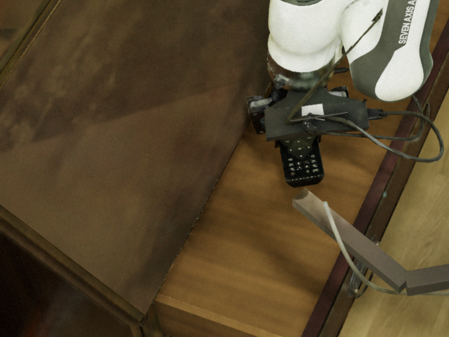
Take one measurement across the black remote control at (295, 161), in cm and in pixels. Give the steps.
Physical size ~ 5.5 cm
Opposite edges: (282, 164), (321, 158)
Size in pixels = sqrt((321 - 282)**2 + (164 - 158)**2) = 39 px
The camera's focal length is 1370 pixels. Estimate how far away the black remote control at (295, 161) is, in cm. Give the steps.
Distance from the camera = focal length * physical size / size in pixels = 1370 * 5.5 / 39 = 193.2 cm
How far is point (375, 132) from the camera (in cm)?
210.5
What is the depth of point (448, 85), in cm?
215.9
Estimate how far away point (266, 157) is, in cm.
209.1
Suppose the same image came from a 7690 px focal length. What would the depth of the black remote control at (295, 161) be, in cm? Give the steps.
Distance from the camera = focal length * physical size / size in pixels = 7690 * 5.5 / 39 = 1084.5 cm
